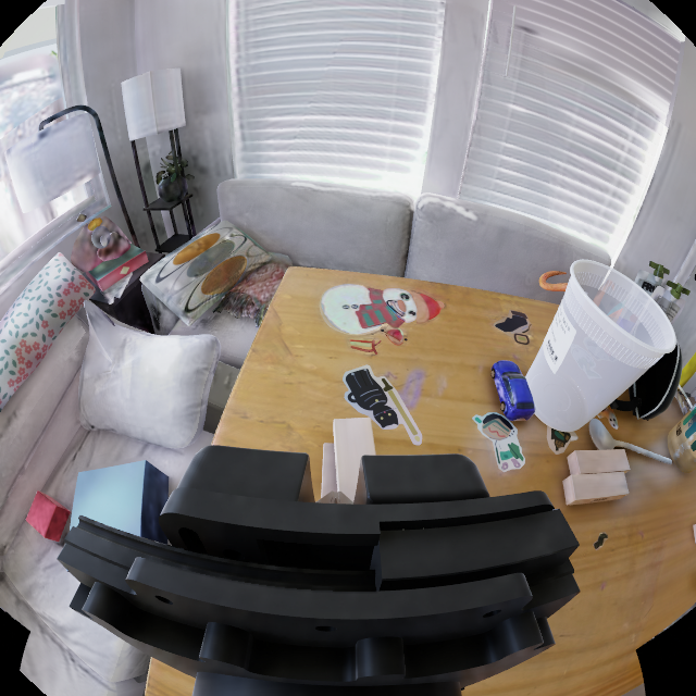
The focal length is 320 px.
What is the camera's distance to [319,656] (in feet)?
0.094

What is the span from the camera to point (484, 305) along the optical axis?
1.283ft

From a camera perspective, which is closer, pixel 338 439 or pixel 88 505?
pixel 338 439

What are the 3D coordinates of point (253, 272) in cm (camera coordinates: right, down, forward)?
(-39.0, -31.3, 125.0)

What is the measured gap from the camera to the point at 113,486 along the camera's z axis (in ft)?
1.981

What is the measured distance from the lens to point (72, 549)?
0.029 m

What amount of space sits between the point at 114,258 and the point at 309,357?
4.315 ft

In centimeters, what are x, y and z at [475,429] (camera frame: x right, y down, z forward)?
(11.6, 7.3, 26.5)

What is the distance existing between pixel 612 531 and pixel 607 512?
0.020 meters

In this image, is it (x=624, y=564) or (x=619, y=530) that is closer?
(x=624, y=564)

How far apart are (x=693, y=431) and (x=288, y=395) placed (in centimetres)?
45.6

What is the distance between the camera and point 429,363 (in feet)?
1.039

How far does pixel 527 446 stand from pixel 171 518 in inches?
11.68

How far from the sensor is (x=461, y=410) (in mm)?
279

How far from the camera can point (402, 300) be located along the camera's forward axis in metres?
0.386

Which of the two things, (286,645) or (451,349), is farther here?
(451,349)

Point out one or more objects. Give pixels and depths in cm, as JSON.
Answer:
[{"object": "shelf lamp", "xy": [148, 106], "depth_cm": 93.1}, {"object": "wooden block", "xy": [604, 492], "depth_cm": 19.9}, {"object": "translucent plastic cup", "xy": [588, 372], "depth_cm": 20.1}, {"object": "blue toy car", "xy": [517, 387], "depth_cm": 26.9}, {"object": "patterned cushion", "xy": [183, 288], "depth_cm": 101.5}, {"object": "arc lamp", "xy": [75, 160], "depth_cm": 63.8}]

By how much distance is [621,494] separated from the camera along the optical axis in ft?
0.637
